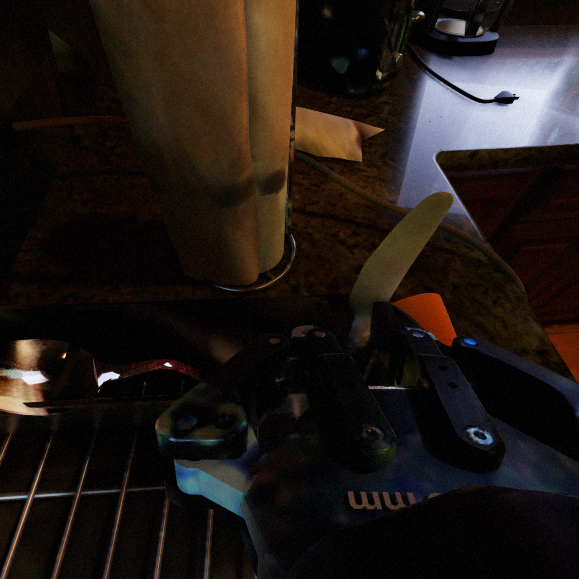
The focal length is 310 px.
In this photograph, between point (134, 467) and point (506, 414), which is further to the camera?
point (134, 467)

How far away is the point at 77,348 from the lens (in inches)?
7.06

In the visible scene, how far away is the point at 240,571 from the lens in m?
0.206

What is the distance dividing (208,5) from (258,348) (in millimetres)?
187

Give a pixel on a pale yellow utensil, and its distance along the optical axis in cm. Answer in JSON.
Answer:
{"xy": [383, 271], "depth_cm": 16.3}

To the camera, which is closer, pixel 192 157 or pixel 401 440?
pixel 401 440

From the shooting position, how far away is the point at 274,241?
35.3cm

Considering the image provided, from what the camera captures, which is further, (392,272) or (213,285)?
(213,285)

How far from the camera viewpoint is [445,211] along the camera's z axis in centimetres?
14.1

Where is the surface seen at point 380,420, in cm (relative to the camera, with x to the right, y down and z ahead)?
(2.2, 3.2, 7.6)

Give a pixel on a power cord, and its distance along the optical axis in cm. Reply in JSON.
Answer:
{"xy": [317, 165], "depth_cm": 39.2}

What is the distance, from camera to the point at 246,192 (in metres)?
0.278

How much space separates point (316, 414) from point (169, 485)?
0.145 feet

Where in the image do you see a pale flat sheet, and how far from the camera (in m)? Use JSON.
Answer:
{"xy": [340, 135], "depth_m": 0.547}

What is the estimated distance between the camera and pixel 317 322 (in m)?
0.144

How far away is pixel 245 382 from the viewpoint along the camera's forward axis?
10.0 cm

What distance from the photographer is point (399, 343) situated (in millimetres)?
133

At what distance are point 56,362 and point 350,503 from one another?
0.589 feet

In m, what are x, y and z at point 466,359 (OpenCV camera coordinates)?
(0.069, 0.027, 0.121)

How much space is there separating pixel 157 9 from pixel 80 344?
0.192 m
